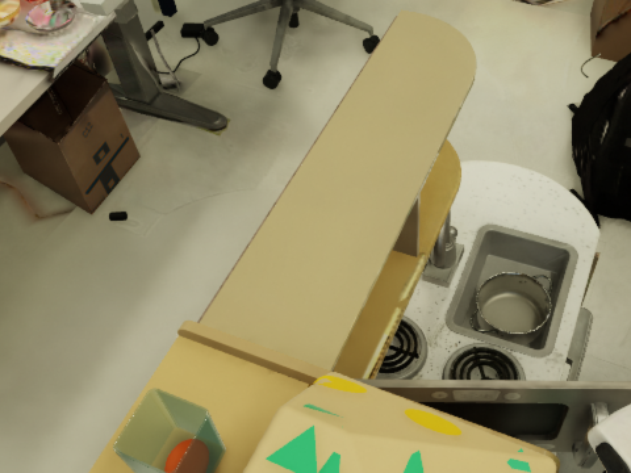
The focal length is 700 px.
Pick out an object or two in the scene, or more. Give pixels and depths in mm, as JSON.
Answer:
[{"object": "silver metal pot", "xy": [523, 305], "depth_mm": 1276}]

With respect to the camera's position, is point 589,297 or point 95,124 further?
point 95,124

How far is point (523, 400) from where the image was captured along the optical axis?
69.4cm

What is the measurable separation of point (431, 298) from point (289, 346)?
1.849 feet

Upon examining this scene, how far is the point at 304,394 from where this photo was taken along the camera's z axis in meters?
0.483

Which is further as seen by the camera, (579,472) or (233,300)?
(579,472)

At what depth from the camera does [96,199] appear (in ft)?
7.306

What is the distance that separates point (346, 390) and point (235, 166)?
185.1 centimetres

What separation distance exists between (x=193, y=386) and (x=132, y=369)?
125.7 centimetres

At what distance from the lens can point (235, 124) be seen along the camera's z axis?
2.431 metres

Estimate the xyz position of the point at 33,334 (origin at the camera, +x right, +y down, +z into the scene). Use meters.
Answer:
(-0.778, 0.271, 1.966)

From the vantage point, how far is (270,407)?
654 millimetres

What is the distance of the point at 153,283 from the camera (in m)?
2.034

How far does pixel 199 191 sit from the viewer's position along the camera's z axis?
224.7cm

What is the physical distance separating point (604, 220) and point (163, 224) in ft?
4.333

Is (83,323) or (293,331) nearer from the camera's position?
(293,331)

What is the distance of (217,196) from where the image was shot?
7.297 feet

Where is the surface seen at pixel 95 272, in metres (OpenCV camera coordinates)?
(-0.646, 0.106, 2.081)
